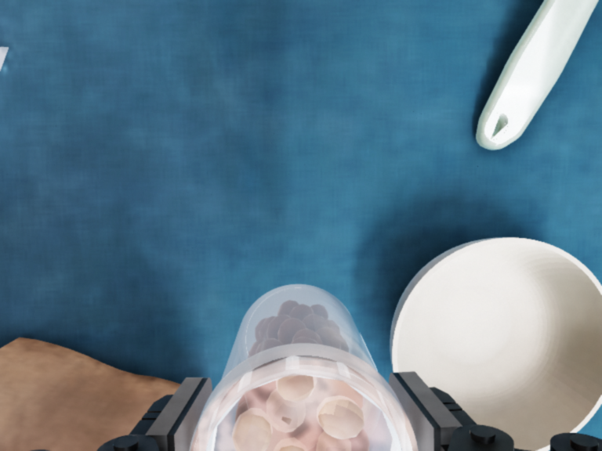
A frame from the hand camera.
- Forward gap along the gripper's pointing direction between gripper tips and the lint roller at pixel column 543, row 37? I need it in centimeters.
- ~14.3 cm.
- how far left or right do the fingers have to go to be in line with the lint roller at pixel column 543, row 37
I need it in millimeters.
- Right: 136 mm.
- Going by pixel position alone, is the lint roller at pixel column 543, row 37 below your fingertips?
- No.
